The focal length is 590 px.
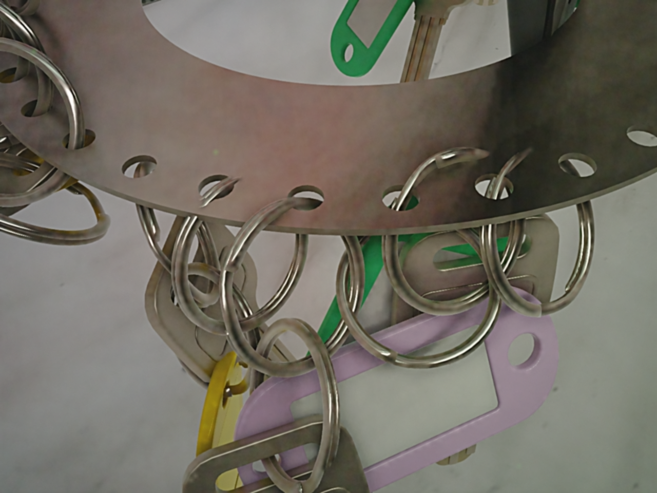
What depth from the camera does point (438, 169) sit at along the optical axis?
68 millimetres

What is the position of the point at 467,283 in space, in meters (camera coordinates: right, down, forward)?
(0.019, 0.005, 0.083)

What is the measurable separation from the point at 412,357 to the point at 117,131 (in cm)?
4.7

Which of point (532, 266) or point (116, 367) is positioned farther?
point (116, 367)

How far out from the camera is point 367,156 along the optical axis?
0.070 meters

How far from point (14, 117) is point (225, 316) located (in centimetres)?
4.3

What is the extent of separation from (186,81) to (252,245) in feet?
0.695

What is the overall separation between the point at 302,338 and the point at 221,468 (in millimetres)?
20

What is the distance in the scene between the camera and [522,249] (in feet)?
0.270

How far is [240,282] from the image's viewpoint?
100 millimetres

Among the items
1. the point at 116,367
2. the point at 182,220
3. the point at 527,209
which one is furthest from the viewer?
the point at 116,367

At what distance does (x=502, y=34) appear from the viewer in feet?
1.359

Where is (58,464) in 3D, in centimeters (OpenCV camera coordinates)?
(-10.2, 8.2, 22.4)

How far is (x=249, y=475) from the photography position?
0.076 meters

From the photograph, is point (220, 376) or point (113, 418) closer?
point (220, 376)

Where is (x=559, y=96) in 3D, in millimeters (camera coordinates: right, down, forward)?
(30, -19, 77)

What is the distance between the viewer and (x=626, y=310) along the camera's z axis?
0.260 meters

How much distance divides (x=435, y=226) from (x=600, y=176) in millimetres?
21

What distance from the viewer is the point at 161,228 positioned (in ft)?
0.993

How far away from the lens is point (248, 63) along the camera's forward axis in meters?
0.401

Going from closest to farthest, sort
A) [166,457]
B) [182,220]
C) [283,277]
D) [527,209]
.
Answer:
[527,209]
[182,220]
[166,457]
[283,277]

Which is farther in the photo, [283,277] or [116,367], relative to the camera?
[283,277]
